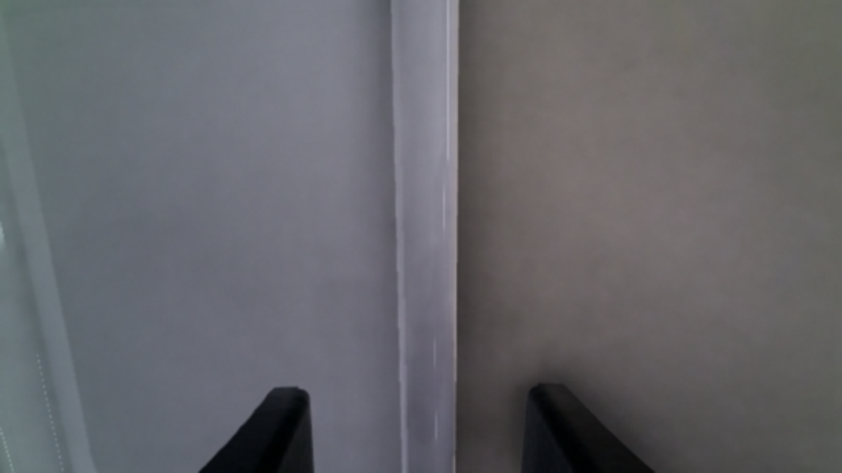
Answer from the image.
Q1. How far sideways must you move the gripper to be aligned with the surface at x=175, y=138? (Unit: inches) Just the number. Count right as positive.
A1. -2.0

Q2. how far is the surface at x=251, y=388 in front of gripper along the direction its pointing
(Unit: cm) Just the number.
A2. 4.8

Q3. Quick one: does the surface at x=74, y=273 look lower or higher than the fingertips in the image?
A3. Higher

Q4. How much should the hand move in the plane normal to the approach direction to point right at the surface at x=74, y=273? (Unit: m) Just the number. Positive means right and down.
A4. (-0.094, 0.013)

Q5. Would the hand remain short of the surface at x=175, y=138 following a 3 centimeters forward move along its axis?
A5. Yes

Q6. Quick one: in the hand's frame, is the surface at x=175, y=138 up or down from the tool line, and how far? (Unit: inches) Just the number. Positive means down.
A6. -1.4

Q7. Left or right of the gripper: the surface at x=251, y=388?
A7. left

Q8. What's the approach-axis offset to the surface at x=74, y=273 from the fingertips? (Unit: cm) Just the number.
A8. 9.7

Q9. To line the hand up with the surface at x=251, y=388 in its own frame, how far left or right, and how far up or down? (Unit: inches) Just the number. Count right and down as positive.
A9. (-1.5, 0.8)

